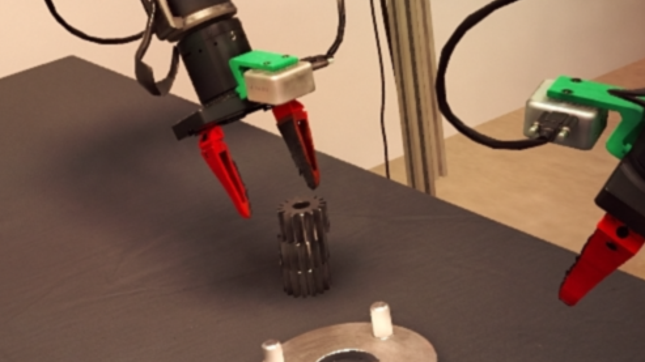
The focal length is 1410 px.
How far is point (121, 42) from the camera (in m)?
1.381
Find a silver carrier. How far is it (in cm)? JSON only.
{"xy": [390, 354], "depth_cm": 107.4}
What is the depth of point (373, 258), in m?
1.253
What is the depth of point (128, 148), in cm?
163.3
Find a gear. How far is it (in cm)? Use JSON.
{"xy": [315, 250], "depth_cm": 119.2}
